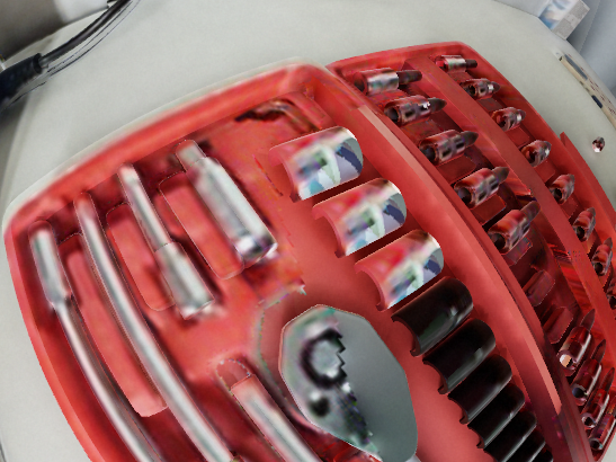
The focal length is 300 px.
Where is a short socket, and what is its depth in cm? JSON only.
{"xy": [395, 277], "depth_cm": 7.5}
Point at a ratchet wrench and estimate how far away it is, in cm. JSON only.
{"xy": [376, 415], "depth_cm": 6.4}
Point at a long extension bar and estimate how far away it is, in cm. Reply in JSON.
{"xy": [70, 322], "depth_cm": 6.6}
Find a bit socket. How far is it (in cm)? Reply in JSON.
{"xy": [501, 230], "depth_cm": 9.0}
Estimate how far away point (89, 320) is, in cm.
6.6
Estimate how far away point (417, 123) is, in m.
0.110
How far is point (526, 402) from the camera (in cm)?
7.4
